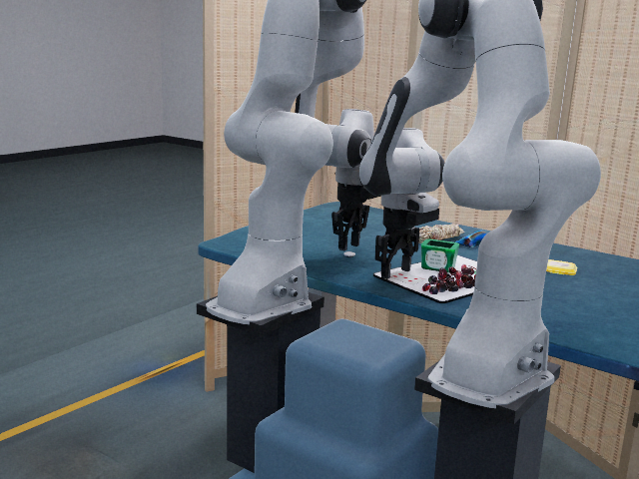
the dark red grapes at [466, 279] depth ... 5.5 feet
distance camera to the white board at [417, 286] ... 5.5 feet
Euclidean the white board at [417, 286]–pixel [517, 87] ... 2.1 feet
estimated depth of the green tub at [442, 252] ... 5.7 feet
